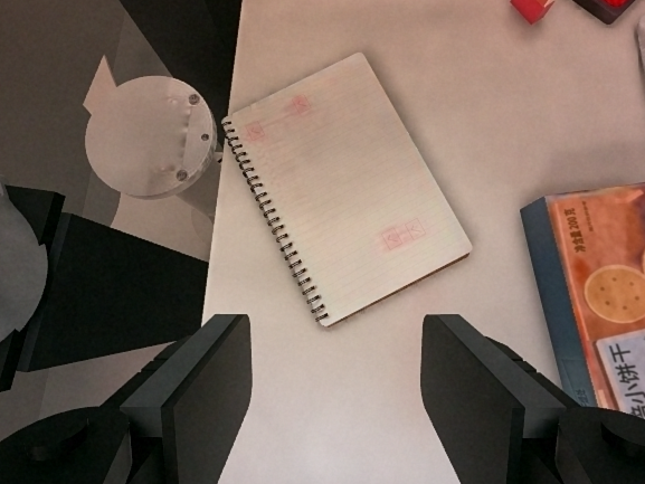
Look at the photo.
Question: Which of these two is further from the camera: point (x=559, y=32), point (x=536, y=364)?
Answer: Point (x=559, y=32)

Question: Which of these two is further from the camera: point (x=641, y=256), point (x=39, y=219)?
Answer: Point (x=39, y=219)

Question: Compute the depth of the white spiral notebook seen at (x=323, y=205) in camera coordinates.
Answer: About 30.1 cm

Question: Distance between the white spiral notebook seen at (x=323, y=205) and point (x=641, y=256) please
Answer: About 24.7 cm

Question: how far away is point (x=311, y=114) from the camera in this shot
Answer: About 31.7 cm

